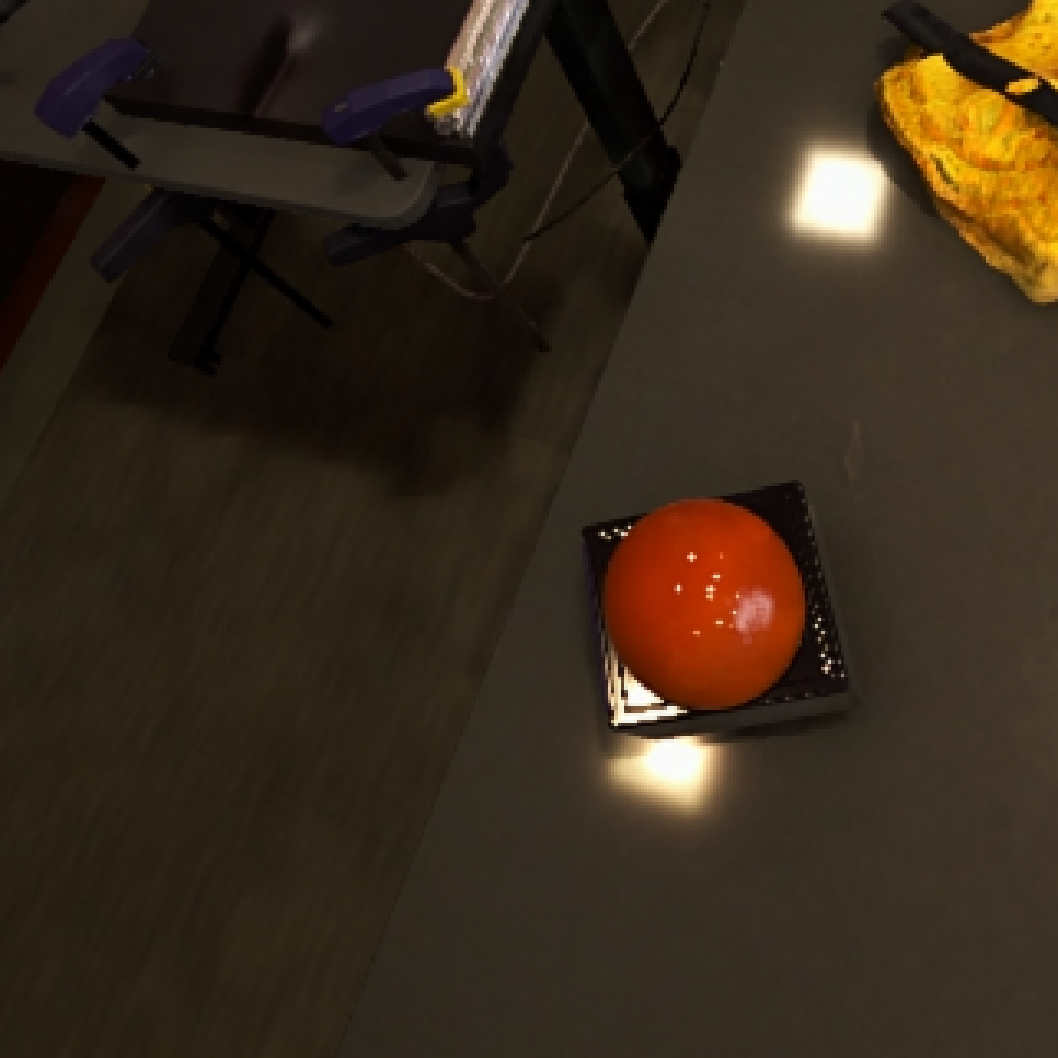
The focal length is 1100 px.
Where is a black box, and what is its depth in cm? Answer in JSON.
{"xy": [737, 599], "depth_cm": 44.9}
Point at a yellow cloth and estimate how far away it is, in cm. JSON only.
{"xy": [1023, 225], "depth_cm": 55.3}
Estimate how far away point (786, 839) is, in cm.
51.2
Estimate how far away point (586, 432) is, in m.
0.625
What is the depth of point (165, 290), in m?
2.030
